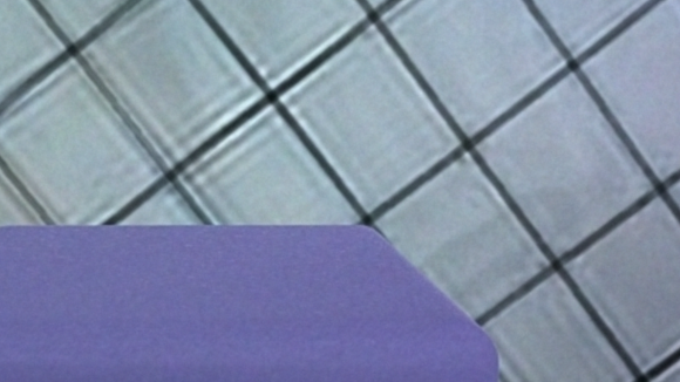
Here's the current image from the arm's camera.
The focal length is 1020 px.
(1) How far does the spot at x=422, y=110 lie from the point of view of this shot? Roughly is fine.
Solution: 31 cm
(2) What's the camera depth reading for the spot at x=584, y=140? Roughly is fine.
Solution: 32 cm
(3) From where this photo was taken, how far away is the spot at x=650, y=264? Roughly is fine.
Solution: 33 cm
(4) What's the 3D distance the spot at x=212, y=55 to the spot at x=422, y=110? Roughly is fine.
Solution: 6 cm
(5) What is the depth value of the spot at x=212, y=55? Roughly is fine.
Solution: 30 cm
